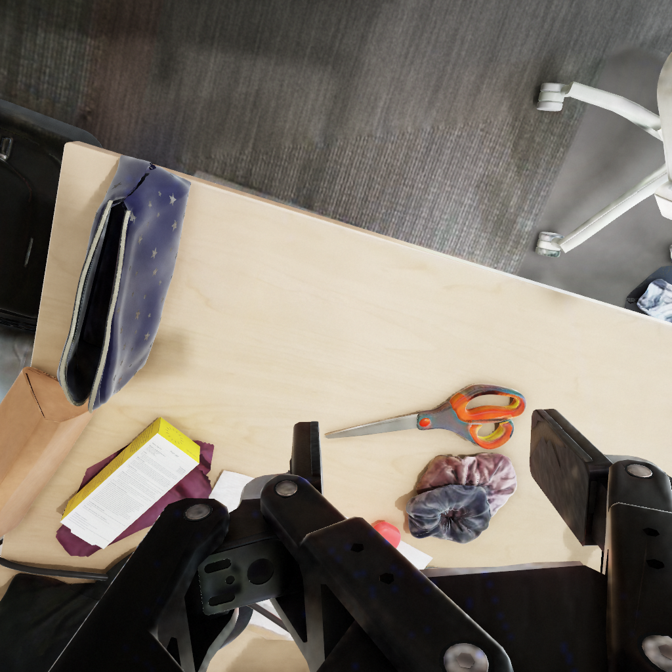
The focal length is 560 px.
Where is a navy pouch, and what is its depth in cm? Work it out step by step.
Pixel: (136, 243)
Edge pixels: (94, 410), (153, 164)
Size in the image = √((153 - 94)² + (410 - 164)²) = 253 px
True size ≈ 18.5 cm
Distance = focal length × true size / size in the image = 560 × 18.5 / 253 = 40.9 cm
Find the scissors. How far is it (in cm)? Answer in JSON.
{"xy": [448, 411], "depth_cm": 57.7}
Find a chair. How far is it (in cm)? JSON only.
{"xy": [644, 189], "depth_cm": 119.9}
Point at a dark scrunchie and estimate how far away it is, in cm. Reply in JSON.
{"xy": [466, 504], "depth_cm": 60.6}
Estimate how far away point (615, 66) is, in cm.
123.7
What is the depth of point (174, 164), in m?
1.16
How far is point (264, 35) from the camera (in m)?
1.10
